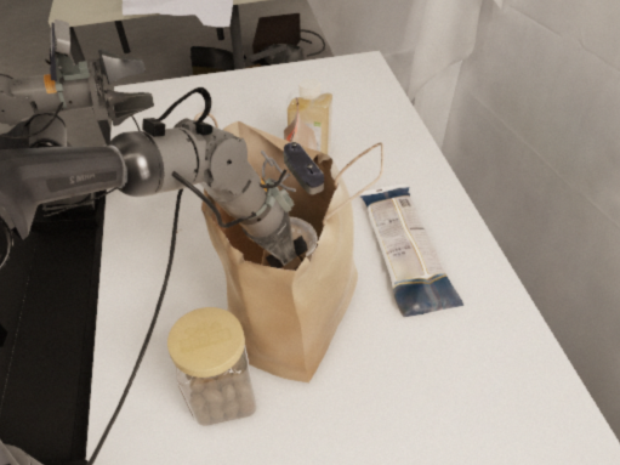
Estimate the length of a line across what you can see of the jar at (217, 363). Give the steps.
Real size ~ 8.7 cm
Edge pixels: (175, 373), (247, 357)
Size in the image = sqrt((247 - 175)**2 + (373 - 357)**2) = 74 px
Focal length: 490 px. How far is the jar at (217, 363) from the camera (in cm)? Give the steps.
Distance from the camera = focal length * real size / size in the image = 490 * 8.7 / 74 = 57.6 cm
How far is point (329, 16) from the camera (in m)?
1.395
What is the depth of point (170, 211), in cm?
95.7
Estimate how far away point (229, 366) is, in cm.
57.3
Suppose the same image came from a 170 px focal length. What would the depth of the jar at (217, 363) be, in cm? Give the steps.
Distance from the camera = focal length * real size / size in the image = 170 * 8.7 / 74 = 20.0 cm
